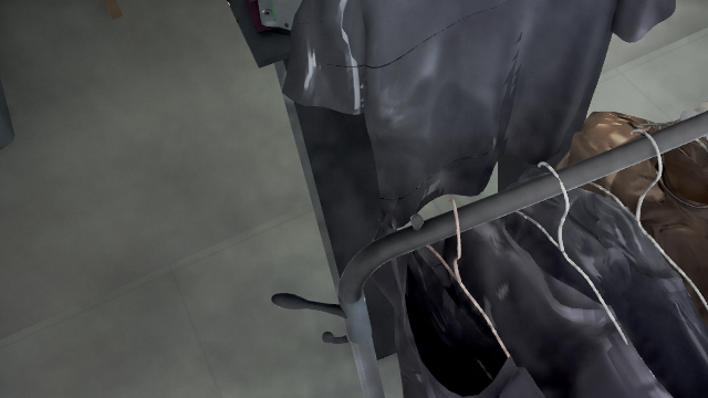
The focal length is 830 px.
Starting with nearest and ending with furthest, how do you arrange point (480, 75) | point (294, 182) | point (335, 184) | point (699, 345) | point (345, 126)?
point (699, 345), point (480, 75), point (345, 126), point (335, 184), point (294, 182)

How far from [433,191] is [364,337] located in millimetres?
465

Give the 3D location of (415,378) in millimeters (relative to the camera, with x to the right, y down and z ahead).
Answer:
(94, 276, 1268)

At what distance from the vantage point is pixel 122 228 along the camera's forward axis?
2.621 meters

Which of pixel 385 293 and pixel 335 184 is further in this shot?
pixel 335 184

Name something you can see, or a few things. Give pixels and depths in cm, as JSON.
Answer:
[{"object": "garment rack", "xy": [353, 272], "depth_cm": 75.3}]

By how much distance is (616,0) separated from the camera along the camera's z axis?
1.161 meters

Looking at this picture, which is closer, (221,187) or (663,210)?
(663,210)

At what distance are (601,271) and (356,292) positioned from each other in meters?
0.352

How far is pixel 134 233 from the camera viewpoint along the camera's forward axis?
102.33 inches

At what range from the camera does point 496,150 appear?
4.160 feet

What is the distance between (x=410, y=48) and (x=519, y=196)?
11.92 inches

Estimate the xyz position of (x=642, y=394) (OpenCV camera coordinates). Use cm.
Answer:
(28.0, 19.0, 80.2)

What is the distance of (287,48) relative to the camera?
131.0 cm

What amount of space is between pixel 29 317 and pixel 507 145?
1.704 metres

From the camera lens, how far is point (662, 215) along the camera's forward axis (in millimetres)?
993

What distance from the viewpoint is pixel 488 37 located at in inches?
42.60

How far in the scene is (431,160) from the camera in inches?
46.59
